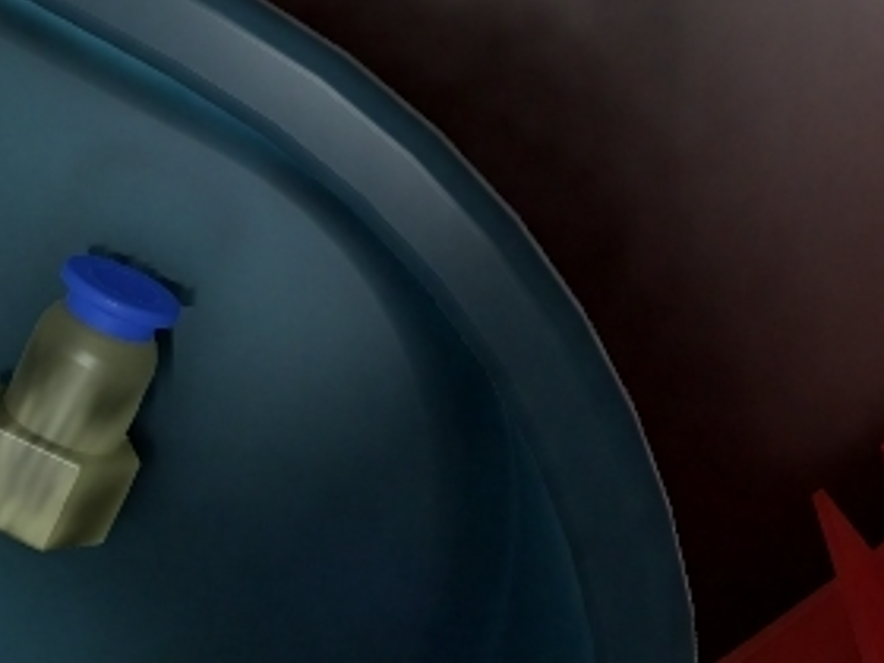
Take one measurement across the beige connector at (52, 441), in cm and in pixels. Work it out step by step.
Actual size ≈ 2.6 cm
Edge pixels: (6, 534), (137, 271)
Size in the image = √((137 − 6)² + (534 − 271)²) = 294 px
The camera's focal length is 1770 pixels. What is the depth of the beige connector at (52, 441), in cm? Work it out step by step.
Distance = focal length × actual size ÷ size in the image = 1770 × 2.6 ÷ 294 = 15.7 cm
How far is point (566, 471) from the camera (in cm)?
10.2
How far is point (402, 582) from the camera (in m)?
0.17
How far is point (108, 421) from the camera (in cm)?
15.6
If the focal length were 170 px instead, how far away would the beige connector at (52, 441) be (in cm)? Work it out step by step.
Distance = focal length × actual size ÷ size in the image = 170 × 2.6 ÷ 294 = 1.5 cm
